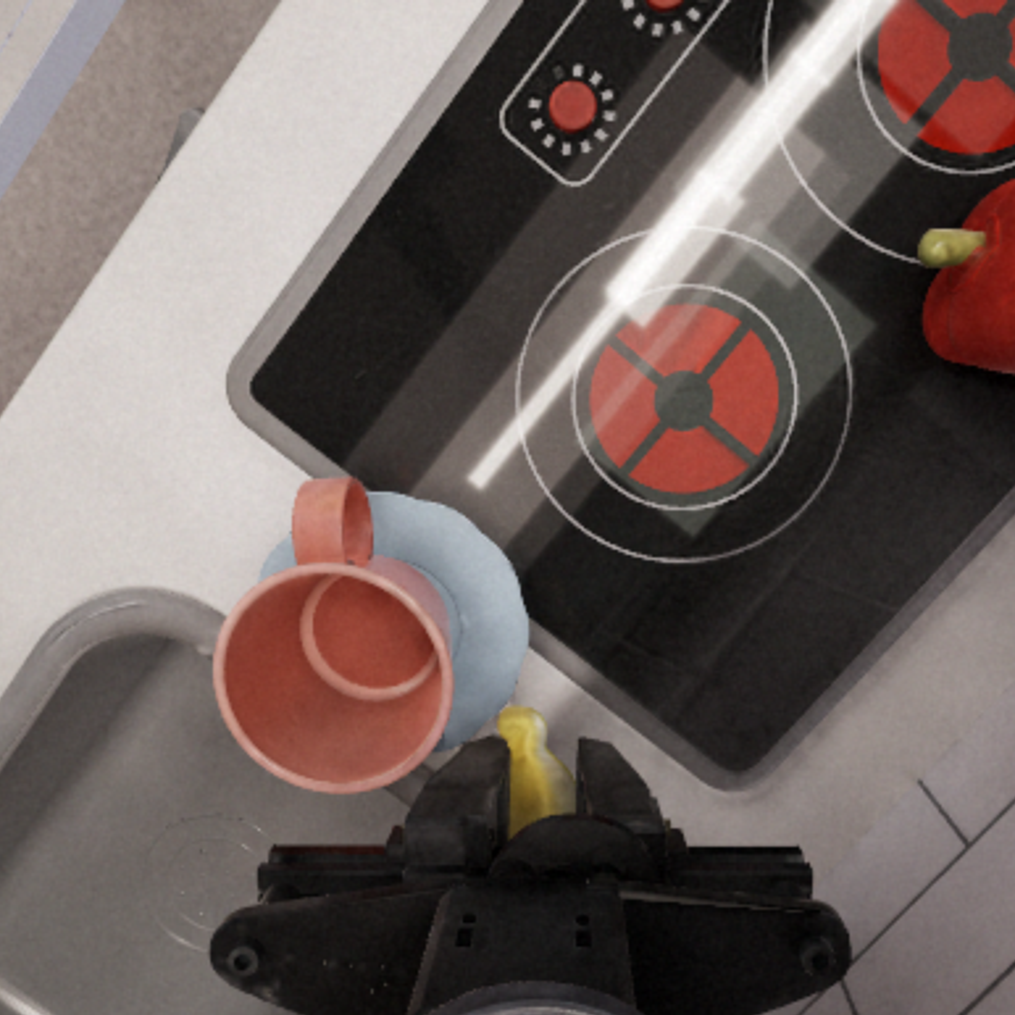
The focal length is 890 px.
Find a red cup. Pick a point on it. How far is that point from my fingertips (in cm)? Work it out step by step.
Where the fingertips would meet: at (542, 787), depth ≈ 20.5 cm
Red cup: at (316, 713), depth ≈ 24.1 cm
Forward = object depth - fingertip depth = 24.1 - 20.5 = 3.6 cm
Right of the fingertips ≈ -6.2 cm
Down from the fingertips ≈ -0.9 cm
Total distance = √(forward² + right² + down²) = √(3.6² + (-6.2)² + (-0.9)²) = 7.2 cm
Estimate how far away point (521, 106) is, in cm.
22.9
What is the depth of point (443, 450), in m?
0.246
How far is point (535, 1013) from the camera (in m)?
0.096
